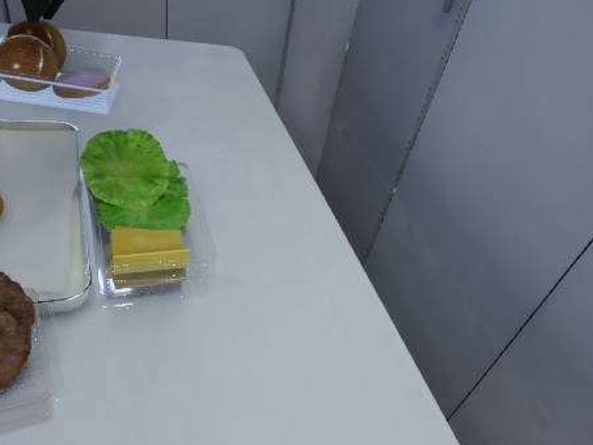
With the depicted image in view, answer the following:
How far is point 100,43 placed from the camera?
3.577 feet

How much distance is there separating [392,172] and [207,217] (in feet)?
1.639

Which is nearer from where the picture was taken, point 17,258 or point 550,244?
point 17,258

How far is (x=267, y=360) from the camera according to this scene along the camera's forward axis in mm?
552

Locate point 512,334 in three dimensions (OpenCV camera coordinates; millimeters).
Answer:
(357, 184, 749)

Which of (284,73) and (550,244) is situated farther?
(284,73)

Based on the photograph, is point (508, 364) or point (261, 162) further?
point (261, 162)

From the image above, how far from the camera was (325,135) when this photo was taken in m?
1.393

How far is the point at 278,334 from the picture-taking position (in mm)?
584

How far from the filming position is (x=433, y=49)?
3.016ft

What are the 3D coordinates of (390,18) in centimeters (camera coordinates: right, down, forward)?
(20.3, -42.6, 105.3)

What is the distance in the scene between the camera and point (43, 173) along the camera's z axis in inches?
27.94

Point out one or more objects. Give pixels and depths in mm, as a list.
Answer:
- green lettuce leaf (105, 157): 643 mm
- clear box (28, 93): 850 mm

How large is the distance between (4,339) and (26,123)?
0.418 m

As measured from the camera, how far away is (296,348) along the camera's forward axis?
57.2 cm

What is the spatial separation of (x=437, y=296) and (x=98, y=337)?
638 millimetres

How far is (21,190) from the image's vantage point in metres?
0.690

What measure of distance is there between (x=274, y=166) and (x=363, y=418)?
48.6 centimetres
